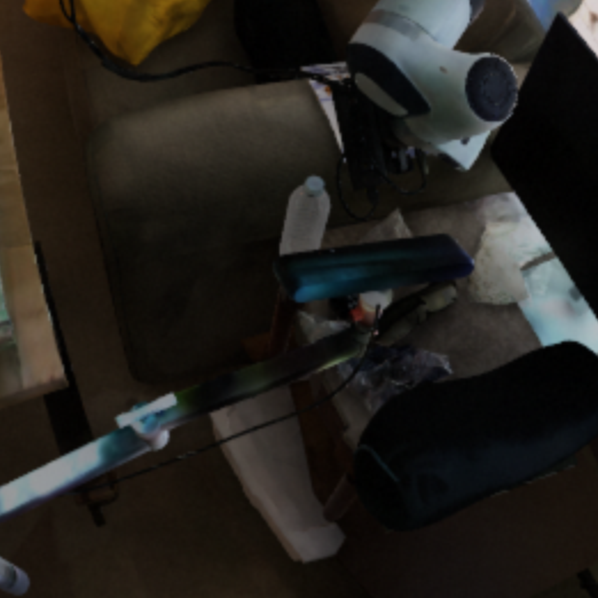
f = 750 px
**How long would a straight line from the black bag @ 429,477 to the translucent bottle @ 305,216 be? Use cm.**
42 cm.

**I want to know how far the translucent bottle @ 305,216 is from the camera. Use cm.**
111 cm.

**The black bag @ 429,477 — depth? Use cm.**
93 cm.

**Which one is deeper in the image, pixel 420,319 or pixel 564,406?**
Pixel 420,319.

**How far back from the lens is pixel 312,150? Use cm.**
119 cm.

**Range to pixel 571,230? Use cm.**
113 cm.

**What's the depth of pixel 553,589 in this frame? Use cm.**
165 cm.

